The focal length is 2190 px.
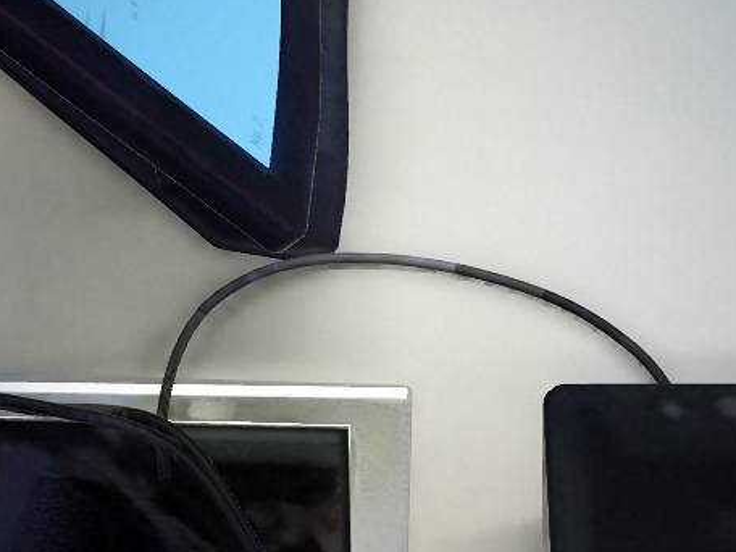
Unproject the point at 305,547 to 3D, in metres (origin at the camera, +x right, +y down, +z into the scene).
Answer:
(-0.021, 0.093, 0.753)

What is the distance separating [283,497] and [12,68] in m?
0.253

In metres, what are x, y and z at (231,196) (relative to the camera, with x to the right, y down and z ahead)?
(-0.047, -0.028, 0.761)

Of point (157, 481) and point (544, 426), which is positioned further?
point (157, 481)

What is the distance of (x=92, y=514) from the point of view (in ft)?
2.513

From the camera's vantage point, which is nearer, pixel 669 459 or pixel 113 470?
pixel 669 459

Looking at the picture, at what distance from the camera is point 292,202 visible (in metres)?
0.783

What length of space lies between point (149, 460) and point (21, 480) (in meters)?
0.045

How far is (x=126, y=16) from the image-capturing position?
0.756 metres

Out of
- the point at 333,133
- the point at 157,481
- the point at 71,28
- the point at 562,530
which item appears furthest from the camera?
the point at 333,133

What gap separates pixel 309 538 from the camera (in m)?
0.756

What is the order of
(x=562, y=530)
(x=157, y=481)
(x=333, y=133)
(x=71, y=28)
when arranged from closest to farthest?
1. (x=562, y=530)
2. (x=71, y=28)
3. (x=157, y=481)
4. (x=333, y=133)

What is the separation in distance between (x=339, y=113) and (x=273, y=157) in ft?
0.380

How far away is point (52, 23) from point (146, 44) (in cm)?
4.6

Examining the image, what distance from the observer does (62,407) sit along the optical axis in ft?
2.553

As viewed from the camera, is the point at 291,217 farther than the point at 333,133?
No

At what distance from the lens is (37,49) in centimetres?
71.3

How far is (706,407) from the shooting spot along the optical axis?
0.704 meters

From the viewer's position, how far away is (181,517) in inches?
30.07

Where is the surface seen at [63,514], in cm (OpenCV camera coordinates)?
(-10.6, 8.3, 76.6)

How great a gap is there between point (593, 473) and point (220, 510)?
0.139m

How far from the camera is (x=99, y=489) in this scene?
77.3cm
